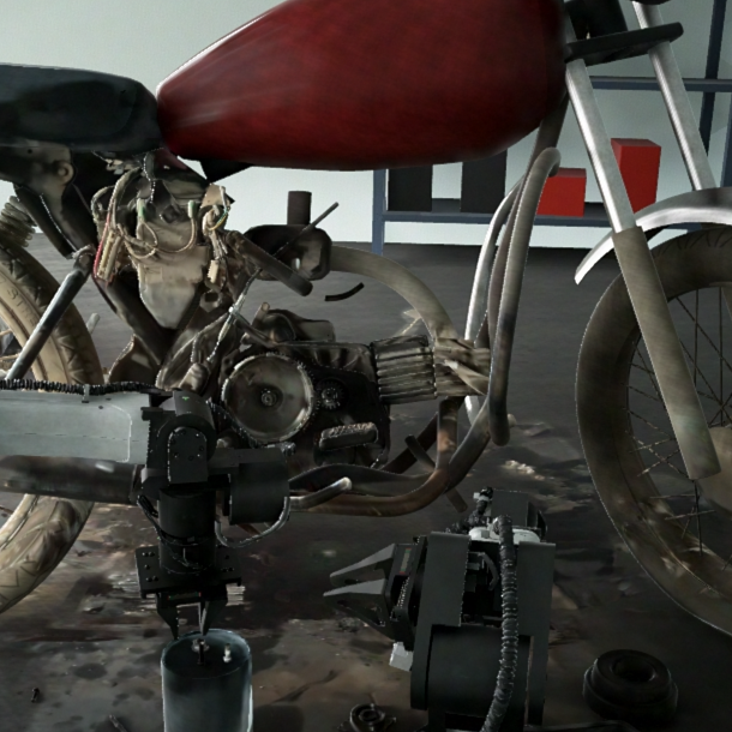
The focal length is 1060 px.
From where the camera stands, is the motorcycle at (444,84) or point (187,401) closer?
Point (187,401)
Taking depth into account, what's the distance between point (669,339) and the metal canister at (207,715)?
0.69 metres
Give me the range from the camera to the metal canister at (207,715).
1.11 metres
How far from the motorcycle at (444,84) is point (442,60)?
0.03 metres
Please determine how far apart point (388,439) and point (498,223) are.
0.42 metres
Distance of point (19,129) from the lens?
1.28 metres
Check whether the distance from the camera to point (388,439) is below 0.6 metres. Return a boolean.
False
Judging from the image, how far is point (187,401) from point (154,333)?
0.35 metres
